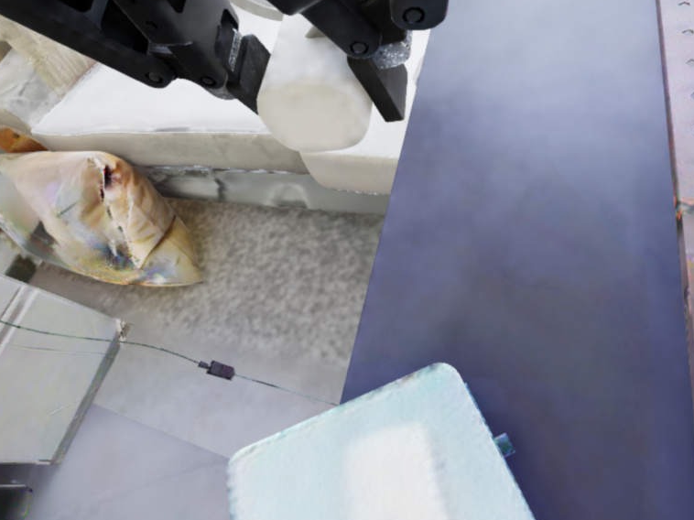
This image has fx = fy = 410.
The spot at column 259, row 498 is less than 92 millimetres from camera, true? Answer yes or no.
Answer:
No.
The spot at column 54, row 71 is less than 500 millimetres from camera, true? Answer yes or no.
Answer:
No.
The spot at column 289, row 178 is less than 2000 millimetres from camera, true? Answer yes or no.
Answer:
Yes.
The large bag @ column 126, row 235 is less than 1700 millimetres from camera, true? Answer yes or no.
Answer:
Yes.
The spot at column 113, row 194 is less than 2600 millimetres from camera, true? Answer yes or no.
Answer:
Yes.
The spot at column 81, row 71 is less than 3000 millimetres from camera, true? Answer yes or no.
Answer:
Yes.
